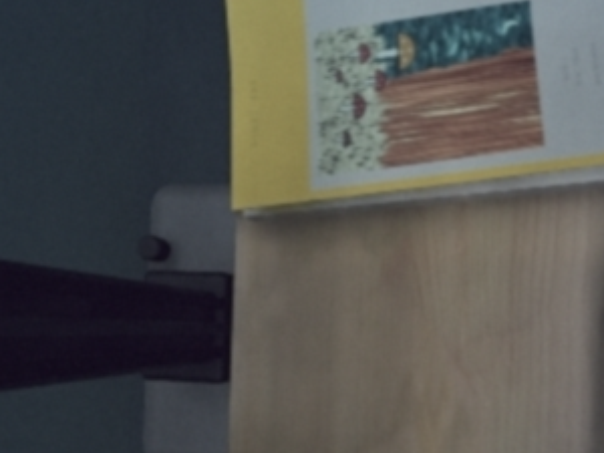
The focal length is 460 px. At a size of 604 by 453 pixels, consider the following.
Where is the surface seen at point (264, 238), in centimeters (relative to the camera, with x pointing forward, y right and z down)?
(27.4, -1.7, 1.0)

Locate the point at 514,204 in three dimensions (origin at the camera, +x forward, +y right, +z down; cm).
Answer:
(23.0, 11.1, -1.1)

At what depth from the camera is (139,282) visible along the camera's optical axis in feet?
1.80

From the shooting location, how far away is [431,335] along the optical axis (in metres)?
0.23

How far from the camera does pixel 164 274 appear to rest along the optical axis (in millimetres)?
719

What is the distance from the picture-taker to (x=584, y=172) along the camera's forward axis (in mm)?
209

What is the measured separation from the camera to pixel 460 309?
0.747ft

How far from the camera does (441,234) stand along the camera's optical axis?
0.24 m

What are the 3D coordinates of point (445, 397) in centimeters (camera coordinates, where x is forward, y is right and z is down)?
(22.0, 7.5, 8.9)

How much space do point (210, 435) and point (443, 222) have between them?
63.5 centimetres

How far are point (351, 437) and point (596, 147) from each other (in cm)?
18.6

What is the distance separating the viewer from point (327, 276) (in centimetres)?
25.6

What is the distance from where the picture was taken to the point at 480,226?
234 millimetres

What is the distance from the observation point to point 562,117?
0.21 meters
